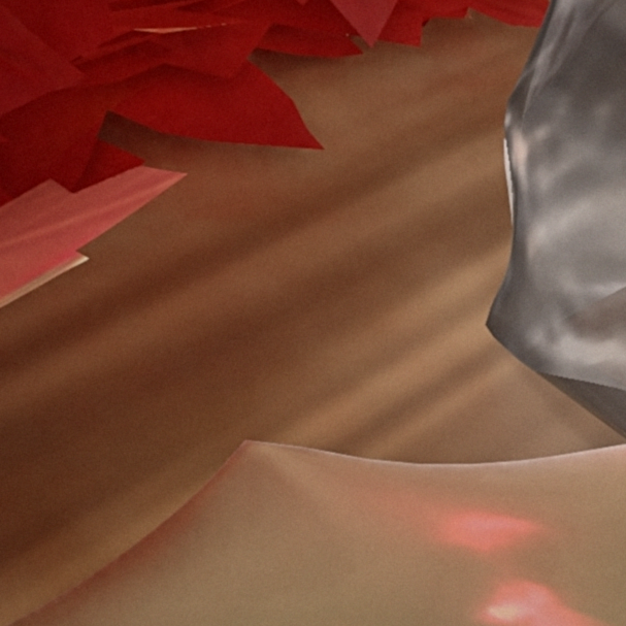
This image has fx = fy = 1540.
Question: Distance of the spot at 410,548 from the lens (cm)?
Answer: 16 cm

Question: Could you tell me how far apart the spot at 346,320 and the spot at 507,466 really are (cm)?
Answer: 10 cm

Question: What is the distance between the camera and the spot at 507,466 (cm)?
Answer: 18 cm

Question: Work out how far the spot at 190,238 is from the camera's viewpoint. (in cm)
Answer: 29 cm

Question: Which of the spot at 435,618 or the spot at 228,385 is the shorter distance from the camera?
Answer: the spot at 435,618

